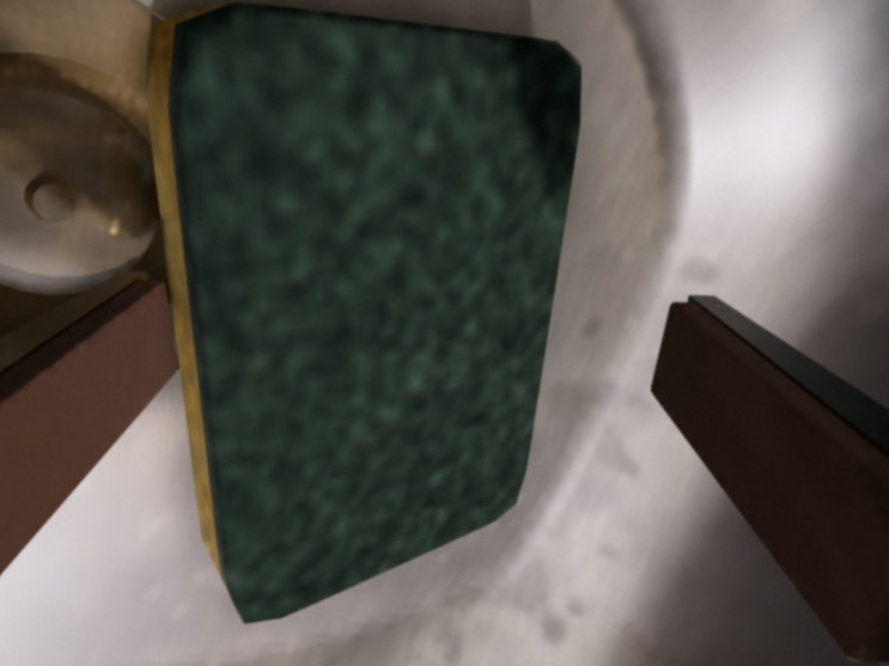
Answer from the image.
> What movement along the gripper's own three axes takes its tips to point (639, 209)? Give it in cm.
6.4 centimeters right, 0.1 centimeters up and 9.0 centimeters forward to reach point (639, 209).
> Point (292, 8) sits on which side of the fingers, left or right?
Looks like left.
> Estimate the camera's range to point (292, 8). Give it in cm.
It's about 7.6 centimeters away.
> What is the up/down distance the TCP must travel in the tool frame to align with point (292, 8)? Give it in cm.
Go 4.4 centimeters up.
